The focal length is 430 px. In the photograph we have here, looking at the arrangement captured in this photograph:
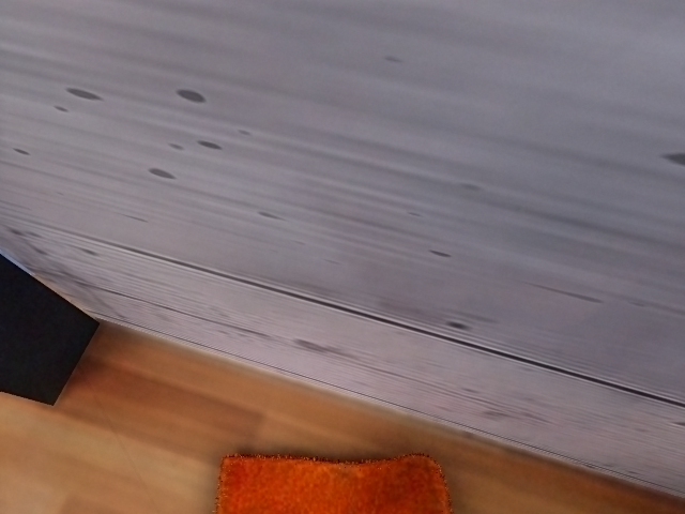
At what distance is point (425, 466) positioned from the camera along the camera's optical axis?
0.183 metres

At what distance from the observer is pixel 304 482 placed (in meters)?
0.193

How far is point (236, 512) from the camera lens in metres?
0.187

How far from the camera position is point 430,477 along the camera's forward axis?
18.1 cm

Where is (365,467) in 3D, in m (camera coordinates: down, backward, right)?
(0.095, -0.192, 0.010)

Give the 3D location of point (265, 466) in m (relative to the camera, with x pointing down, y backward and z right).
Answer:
(0.096, -0.196, -0.035)

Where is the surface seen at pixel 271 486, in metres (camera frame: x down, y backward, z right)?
(0.103, -0.192, -0.032)

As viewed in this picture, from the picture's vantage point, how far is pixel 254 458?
7.78 inches

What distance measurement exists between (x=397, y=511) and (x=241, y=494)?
6.9 centimetres

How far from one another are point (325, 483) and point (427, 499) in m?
0.046

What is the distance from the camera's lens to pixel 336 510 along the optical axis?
0.613 feet

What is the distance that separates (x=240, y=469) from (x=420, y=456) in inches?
3.21

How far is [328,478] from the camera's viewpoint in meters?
0.193

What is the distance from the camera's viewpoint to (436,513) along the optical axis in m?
0.174

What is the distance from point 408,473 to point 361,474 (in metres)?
0.021

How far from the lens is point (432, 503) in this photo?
176 millimetres

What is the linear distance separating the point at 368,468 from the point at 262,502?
4.9 centimetres

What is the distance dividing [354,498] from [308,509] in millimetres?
21
